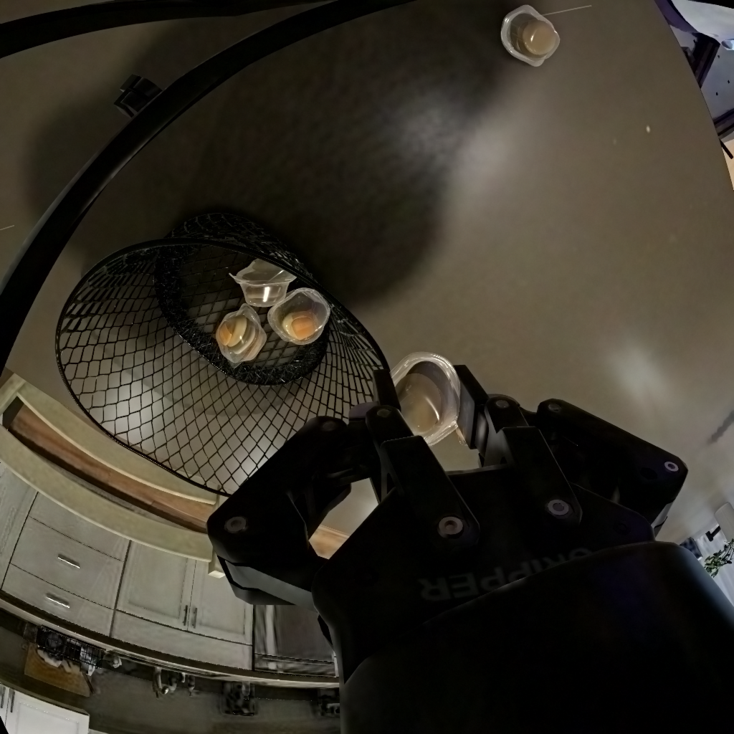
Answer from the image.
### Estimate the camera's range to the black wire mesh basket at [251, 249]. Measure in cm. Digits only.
14

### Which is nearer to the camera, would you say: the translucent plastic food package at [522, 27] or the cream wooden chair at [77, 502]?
translucent plastic food package

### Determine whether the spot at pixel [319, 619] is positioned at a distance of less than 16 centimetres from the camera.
yes

